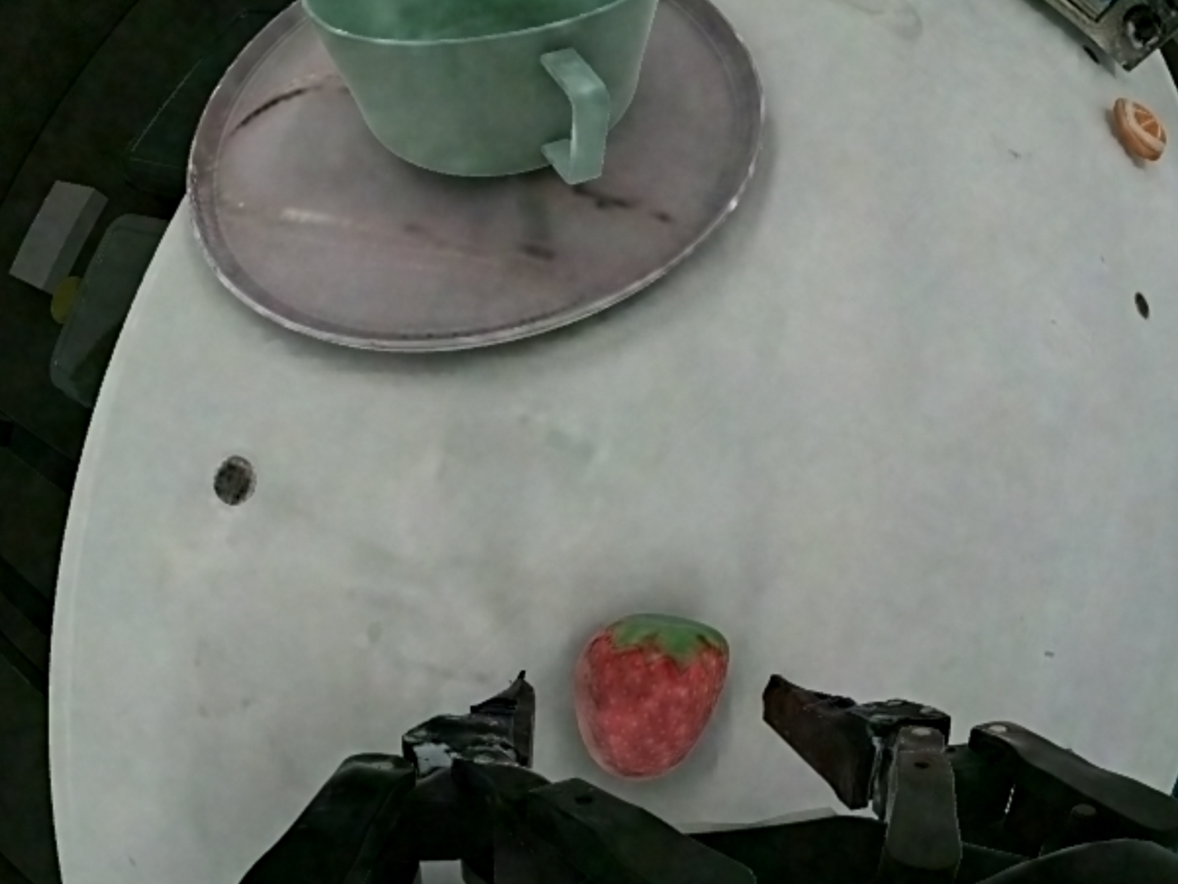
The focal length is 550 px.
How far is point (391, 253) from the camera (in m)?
0.197
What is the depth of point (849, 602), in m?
0.205
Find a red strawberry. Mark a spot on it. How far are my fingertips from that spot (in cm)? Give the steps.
Where the fingertips would meet: pixel (647, 688), depth ≈ 18.8 cm
Red strawberry: pixel (641, 673), depth ≈ 15.7 cm
Forward = object depth - fingertip depth = 15.7 - 18.8 = -3.1 cm
Right of the fingertips ≈ -0.6 cm
Down from the fingertips ≈ -1.5 cm
Total distance = sqrt(forward^2 + right^2 + down^2) = sqrt((-3.1)^2 + (-0.6)^2 + (-1.5)^2) = 3.5 cm
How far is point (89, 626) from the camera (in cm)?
19.3
